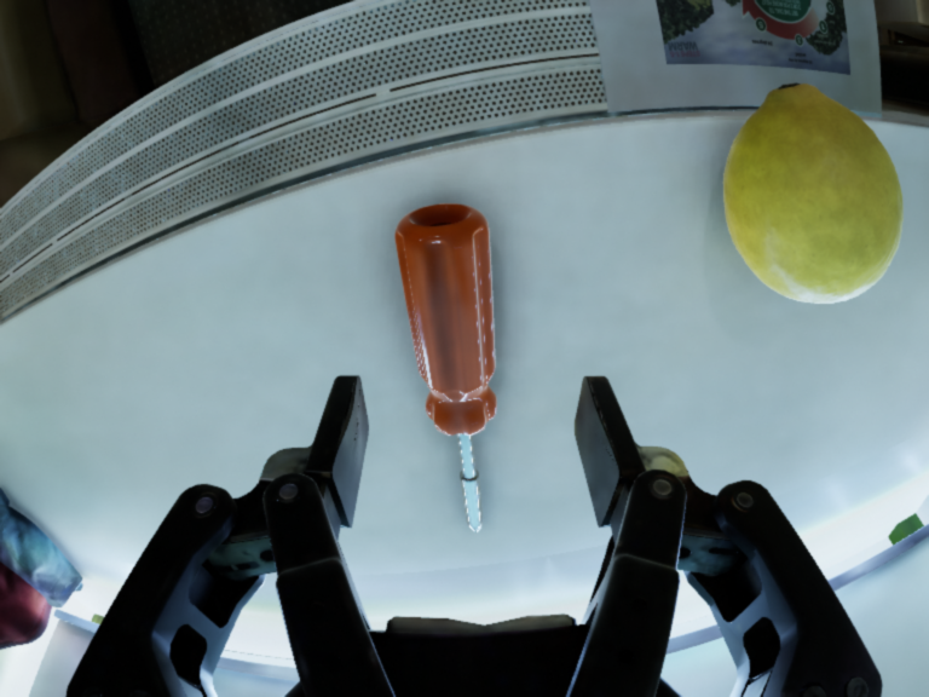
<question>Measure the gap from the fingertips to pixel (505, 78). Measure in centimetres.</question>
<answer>24.1 cm</answer>
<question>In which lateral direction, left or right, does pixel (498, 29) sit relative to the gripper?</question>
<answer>right</answer>
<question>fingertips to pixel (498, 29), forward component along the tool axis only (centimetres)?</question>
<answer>22.0 cm</answer>
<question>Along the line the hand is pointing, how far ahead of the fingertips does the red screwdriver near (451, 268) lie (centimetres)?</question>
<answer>1.6 cm</answer>
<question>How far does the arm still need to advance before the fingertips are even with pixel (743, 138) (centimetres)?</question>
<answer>2.6 cm</answer>
